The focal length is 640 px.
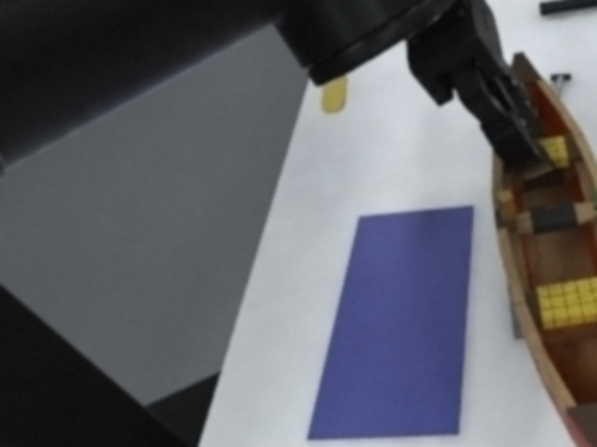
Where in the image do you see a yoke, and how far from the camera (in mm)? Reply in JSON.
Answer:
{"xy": [542, 225], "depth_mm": 464}

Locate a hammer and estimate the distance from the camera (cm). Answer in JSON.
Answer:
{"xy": [582, 2], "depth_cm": 83.3}

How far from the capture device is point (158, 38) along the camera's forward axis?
25.5 centimetres

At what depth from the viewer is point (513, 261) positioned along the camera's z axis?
44.7 centimetres

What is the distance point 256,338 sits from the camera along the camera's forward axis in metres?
0.65

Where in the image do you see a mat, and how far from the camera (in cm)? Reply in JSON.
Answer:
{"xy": [421, 365], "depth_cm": 54.9}

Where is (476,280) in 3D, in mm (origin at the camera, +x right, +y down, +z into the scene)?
(177, 55, 593)

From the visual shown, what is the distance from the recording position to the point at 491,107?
0.44 m

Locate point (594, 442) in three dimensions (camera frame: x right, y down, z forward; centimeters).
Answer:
(16.6, 12.3, 32.1)

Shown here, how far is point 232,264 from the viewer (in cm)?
190.4

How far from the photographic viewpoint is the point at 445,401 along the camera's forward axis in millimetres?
515

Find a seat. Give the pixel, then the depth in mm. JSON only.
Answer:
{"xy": [596, 302], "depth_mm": 399}

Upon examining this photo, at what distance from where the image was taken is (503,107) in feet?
1.52

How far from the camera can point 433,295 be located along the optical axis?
59.7cm
